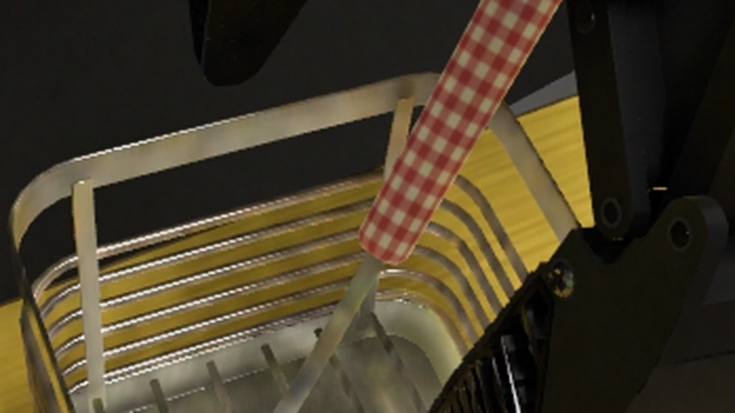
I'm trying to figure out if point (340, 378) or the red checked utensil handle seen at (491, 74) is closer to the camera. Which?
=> the red checked utensil handle seen at (491, 74)
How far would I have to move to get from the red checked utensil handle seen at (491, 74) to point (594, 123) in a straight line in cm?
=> about 10.3 centimetres
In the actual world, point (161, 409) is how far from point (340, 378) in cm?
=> about 4.2 centimetres
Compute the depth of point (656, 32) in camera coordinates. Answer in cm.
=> about 19.6 centimetres
